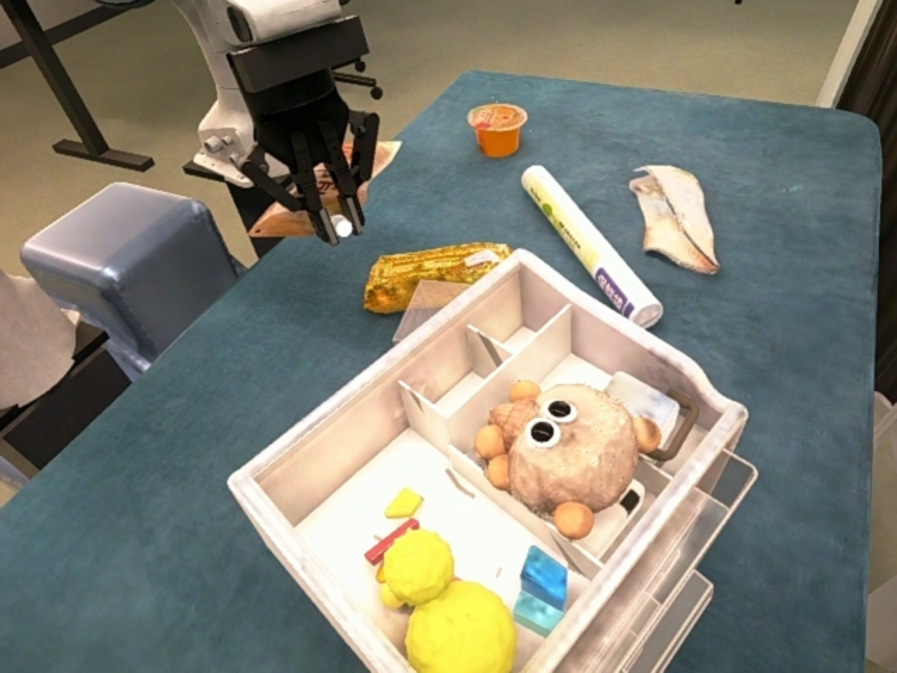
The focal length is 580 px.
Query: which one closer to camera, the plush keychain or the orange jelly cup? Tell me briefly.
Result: The plush keychain is nearer.
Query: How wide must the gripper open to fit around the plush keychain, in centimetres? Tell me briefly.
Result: It's about 7.3 cm across.
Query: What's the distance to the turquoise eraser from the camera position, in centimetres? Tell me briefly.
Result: The turquoise eraser sits about 25.6 cm away.
